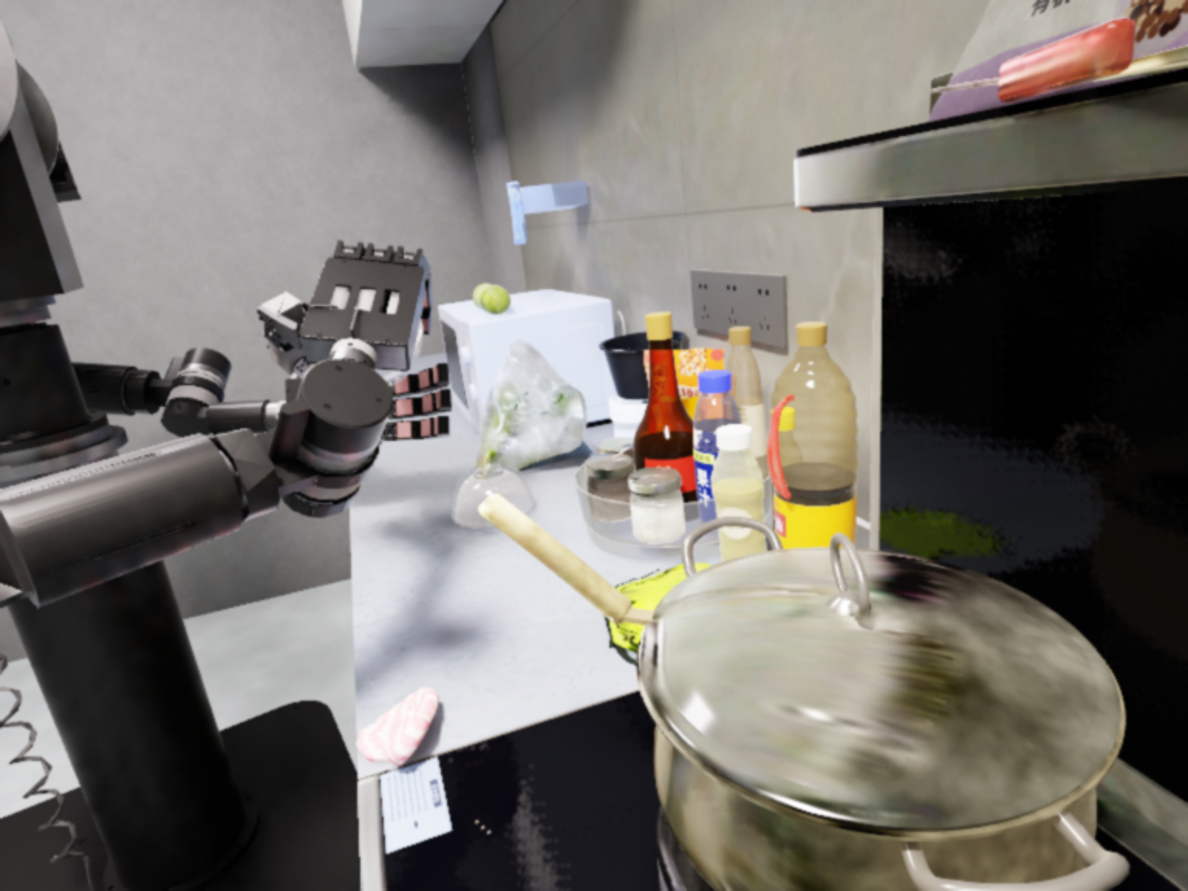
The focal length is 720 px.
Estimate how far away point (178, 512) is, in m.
0.48
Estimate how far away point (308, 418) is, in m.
0.53
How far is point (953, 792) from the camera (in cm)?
30.0
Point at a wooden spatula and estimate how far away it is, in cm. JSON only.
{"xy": [604, 599], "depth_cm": 46.2}
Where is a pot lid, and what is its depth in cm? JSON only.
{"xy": [890, 710], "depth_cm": 33.2}
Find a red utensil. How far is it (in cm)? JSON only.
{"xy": [1111, 40], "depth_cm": 26.5}
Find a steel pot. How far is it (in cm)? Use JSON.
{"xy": [1007, 859], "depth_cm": 31.1}
